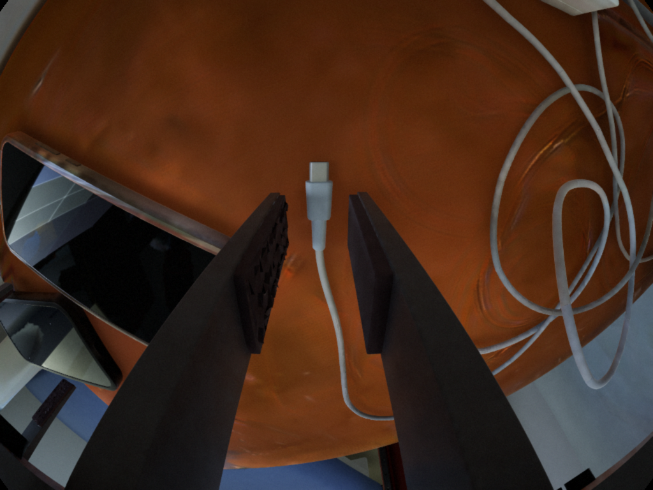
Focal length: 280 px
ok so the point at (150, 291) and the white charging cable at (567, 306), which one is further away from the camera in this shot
The point at (150, 291)
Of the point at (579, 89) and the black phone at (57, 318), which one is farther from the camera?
The black phone at (57, 318)
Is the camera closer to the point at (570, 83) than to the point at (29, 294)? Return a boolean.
True
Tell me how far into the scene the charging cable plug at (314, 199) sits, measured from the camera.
About 9.7 cm
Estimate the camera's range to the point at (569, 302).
About 6.5 cm
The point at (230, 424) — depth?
About 3.6 cm
